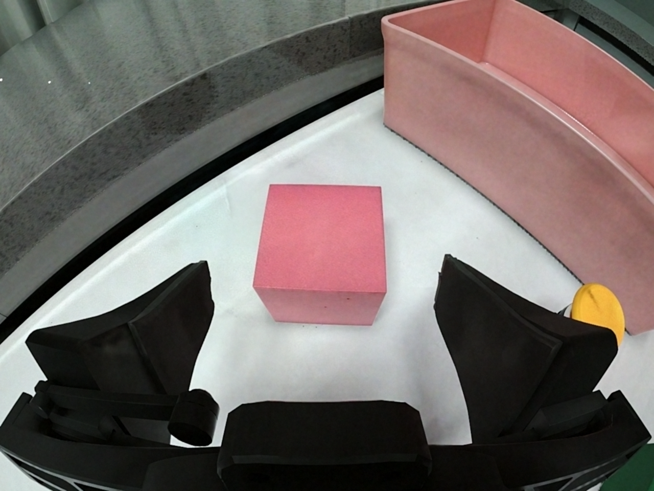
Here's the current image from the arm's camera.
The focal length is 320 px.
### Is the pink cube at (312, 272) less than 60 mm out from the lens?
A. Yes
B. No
B. No

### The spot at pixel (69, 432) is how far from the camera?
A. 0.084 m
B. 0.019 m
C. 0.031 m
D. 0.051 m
D. 0.051 m

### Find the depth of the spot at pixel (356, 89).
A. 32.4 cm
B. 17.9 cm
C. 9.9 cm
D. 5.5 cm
A. 32.4 cm

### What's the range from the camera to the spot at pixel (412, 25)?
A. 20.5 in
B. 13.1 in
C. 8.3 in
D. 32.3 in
C. 8.3 in

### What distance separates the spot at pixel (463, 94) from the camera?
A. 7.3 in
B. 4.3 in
A. 7.3 in

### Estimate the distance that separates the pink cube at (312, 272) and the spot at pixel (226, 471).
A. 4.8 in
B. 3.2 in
A. 4.8 in

